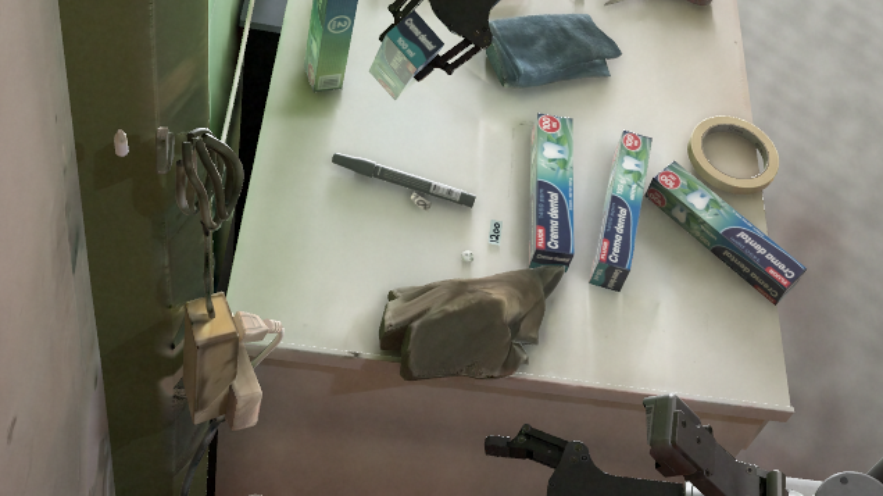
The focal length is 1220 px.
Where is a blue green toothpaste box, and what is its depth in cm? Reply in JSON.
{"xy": [546, 161], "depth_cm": 127.8}
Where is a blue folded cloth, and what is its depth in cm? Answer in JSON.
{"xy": [515, 65], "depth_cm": 136.4}
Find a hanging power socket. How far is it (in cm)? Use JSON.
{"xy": [220, 368], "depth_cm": 96.3}
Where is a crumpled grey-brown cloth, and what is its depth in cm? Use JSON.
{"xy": [492, 336], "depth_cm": 111.2}
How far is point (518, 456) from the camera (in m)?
0.913
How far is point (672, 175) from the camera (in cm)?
130.6
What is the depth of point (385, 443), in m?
1.275
